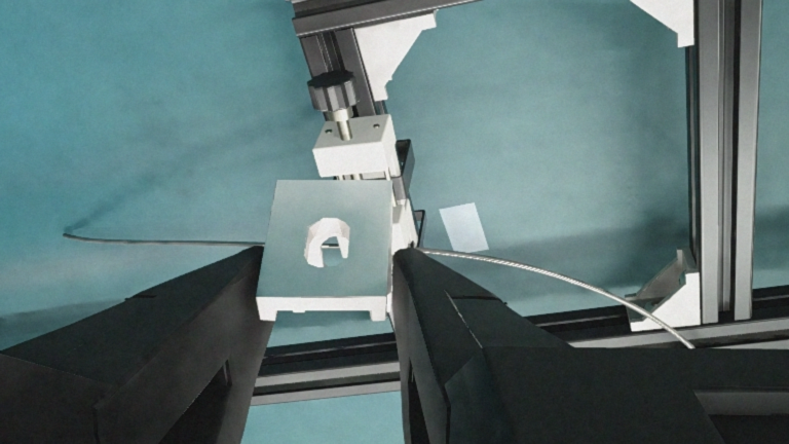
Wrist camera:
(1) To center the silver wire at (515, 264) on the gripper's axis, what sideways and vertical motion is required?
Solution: right: 5.5 centimetres / down: 5.8 centimetres
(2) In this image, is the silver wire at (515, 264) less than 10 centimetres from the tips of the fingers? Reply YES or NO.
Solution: NO
